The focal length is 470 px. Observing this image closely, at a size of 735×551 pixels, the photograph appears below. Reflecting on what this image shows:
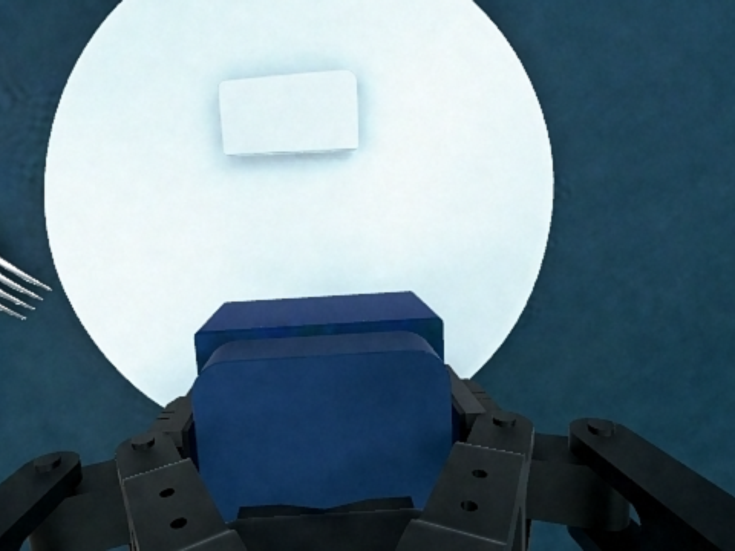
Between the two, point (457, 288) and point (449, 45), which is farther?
point (457, 288)

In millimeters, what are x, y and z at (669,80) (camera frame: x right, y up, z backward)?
(128, 83, -215)

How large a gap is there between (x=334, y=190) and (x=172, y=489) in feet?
0.494

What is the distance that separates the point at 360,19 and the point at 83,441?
231 millimetres

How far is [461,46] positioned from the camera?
191 mm

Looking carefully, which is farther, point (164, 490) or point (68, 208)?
point (68, 208)

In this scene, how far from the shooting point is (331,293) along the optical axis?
21.4 cm

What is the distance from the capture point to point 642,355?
0.236 metres

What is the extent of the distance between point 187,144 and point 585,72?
0.570 feet

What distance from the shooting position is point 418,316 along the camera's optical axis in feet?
0.417

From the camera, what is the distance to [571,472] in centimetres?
10.1

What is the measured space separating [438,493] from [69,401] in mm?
208

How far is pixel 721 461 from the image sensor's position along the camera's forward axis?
24.9cm

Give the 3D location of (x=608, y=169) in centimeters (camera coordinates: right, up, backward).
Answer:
(10.5, 4.7, -21.9)

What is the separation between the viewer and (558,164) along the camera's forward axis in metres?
0.216

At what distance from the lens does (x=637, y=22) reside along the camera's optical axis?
0.210 m
